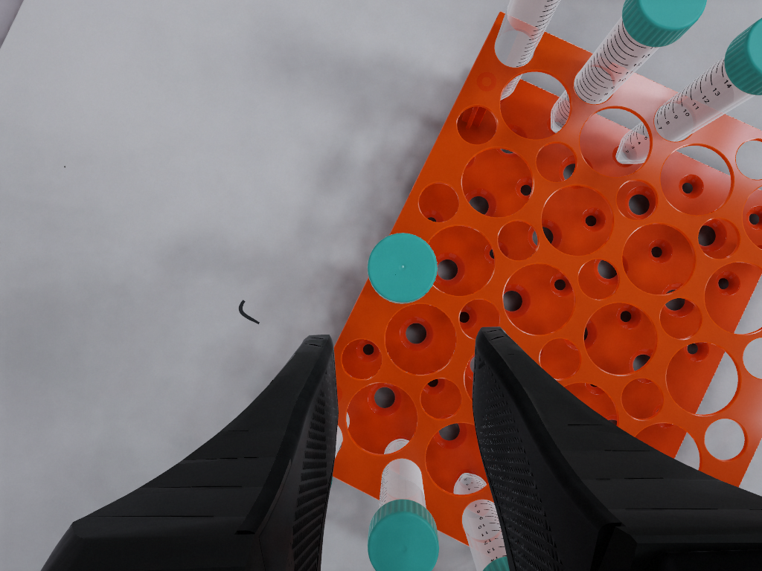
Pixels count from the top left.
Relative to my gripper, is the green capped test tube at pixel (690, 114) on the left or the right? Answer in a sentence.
For alignment with the green capped test tube at pixel (690, 114), the direction of travel is right.
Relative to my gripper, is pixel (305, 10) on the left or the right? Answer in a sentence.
For alignment with pixel (305, 10), the direction of travel is left.
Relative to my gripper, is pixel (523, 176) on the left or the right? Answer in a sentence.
For alignment with pixel (523, 176), the direction of travel is right.
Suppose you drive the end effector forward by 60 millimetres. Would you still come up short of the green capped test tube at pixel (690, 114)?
yep
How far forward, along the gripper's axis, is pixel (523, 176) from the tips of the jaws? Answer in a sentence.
Ignoring sideways offset, pixel (523, 176) is ahead of the fingertips along the tool axis by 161 millimetres.
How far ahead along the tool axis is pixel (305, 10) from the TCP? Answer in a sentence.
The approach depth from the fingertips to pixel (305, 10) is about 218 millimetres.
